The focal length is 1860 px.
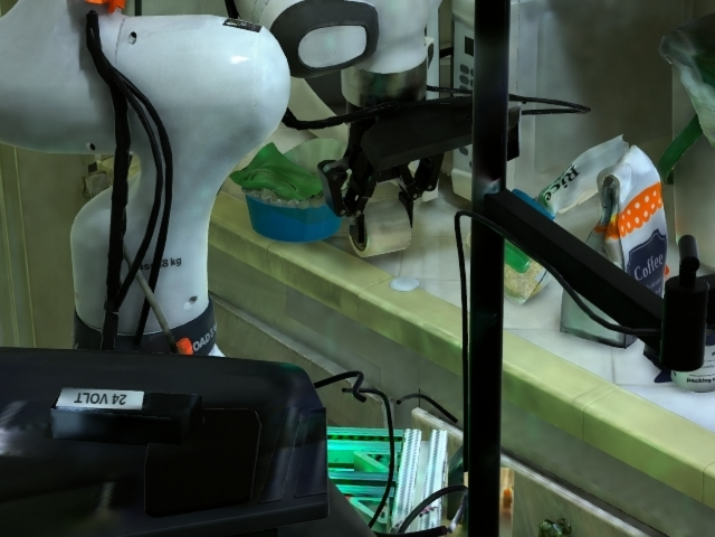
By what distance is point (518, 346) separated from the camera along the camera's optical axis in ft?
5.970

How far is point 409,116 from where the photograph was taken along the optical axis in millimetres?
1860

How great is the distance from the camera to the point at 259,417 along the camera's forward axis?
133.1 cm

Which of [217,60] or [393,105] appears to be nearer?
[217,60]

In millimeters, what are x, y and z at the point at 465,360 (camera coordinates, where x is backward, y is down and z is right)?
(-1331, 66, 77)

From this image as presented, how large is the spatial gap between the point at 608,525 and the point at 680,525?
7.4cm

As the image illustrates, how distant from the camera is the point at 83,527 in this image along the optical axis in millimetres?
1203

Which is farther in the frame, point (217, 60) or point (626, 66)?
point (626, 66)

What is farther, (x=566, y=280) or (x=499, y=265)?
(x=499, y=265)

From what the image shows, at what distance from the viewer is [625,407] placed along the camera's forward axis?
1.709 metres

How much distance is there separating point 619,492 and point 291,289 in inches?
19.43

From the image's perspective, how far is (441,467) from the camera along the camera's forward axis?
161.3 centimetres

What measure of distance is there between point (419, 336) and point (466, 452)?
1.691ft

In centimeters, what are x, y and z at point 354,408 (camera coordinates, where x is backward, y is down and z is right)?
(-200.2, 15.1, -0.3)

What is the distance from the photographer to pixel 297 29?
69.56 inches

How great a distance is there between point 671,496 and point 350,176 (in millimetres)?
510

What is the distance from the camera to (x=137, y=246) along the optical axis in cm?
147.2
